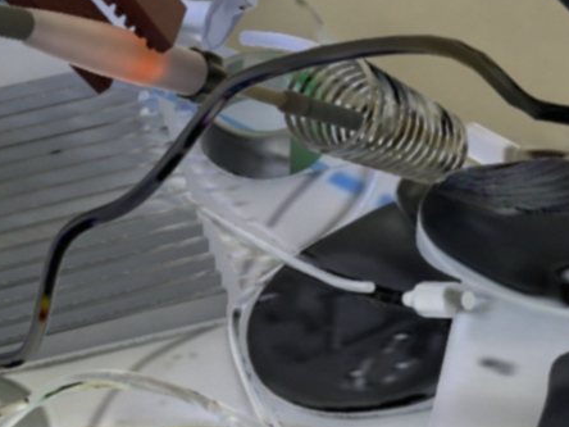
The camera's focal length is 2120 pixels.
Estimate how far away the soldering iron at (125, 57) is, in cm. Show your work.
Real span ≈ 1.3 cm
Endpoints: (119, 79), (133, 33)
Span in the image = √((133 − 119)² + (79 − 33)²) = 48 px
Depth = focal length × real span / span in the image = 2120 × 1.3 / 48 = 57.4 cm
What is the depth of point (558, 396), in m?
0.606
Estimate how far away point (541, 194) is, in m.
0.665
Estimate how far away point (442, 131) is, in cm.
67.2
